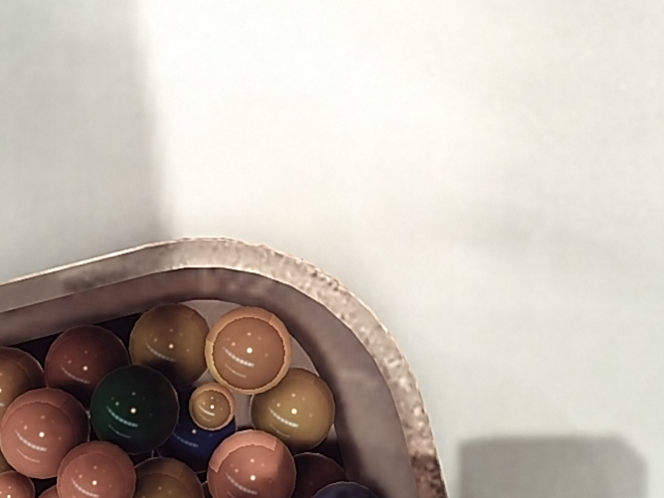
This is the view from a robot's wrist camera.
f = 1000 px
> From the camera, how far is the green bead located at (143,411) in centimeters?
18.6 cm
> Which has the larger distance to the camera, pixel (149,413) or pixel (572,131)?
pixel (572,131)
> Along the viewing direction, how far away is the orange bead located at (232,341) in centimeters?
19.3 cm
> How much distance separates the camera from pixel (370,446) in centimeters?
19.4 cm
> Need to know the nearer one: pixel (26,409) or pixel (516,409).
pixel (26,409)
